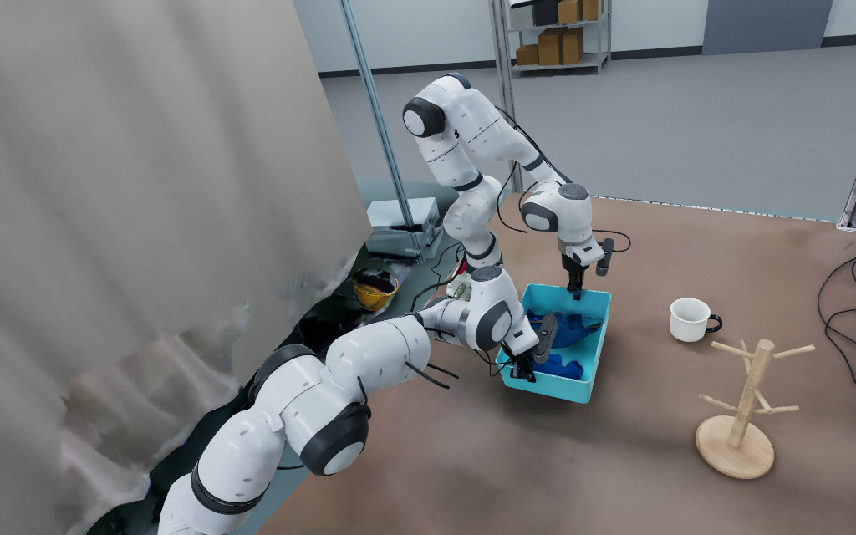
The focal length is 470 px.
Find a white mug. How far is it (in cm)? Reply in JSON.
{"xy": [681, 323], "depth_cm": 127.0}
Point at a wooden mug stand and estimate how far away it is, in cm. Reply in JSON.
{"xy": [736, 458], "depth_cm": 103.0}
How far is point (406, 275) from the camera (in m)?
3.026
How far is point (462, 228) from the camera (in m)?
1.337
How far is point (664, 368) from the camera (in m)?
1.258
